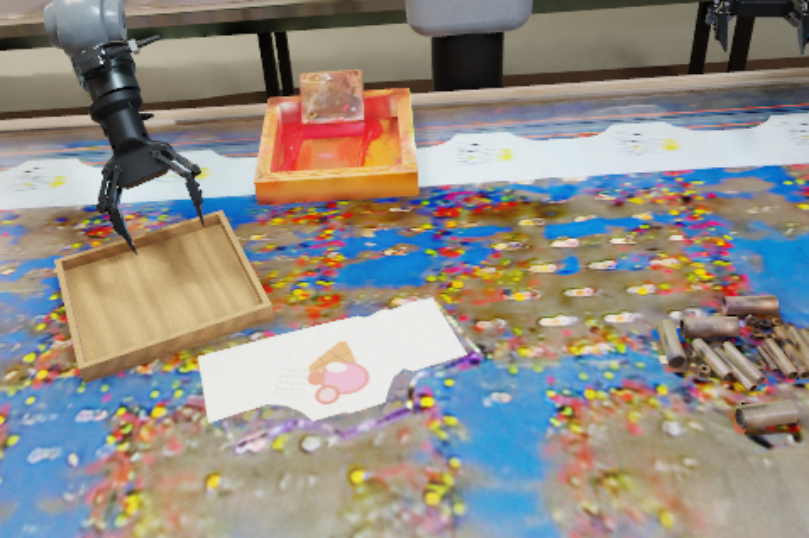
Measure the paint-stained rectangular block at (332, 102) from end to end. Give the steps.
True size ≈ 11.1 cm
Endpoints: (331, 71), (334, 136)
Size in the image = √((334 - 331)² + (136 - 71)²) = 65 px
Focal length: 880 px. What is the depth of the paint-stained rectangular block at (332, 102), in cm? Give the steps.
Depth = focal length × true size / size in the image = 880 × 11.1 / 65 = 150.3 cm
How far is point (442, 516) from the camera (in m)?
0.86
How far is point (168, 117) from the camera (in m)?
1.56
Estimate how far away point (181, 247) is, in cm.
123.6
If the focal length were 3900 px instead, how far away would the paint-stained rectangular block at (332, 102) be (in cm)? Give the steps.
Depth = focal length × true size / size in the image = 3900 × 11.1 / 65 = 666.0 cm
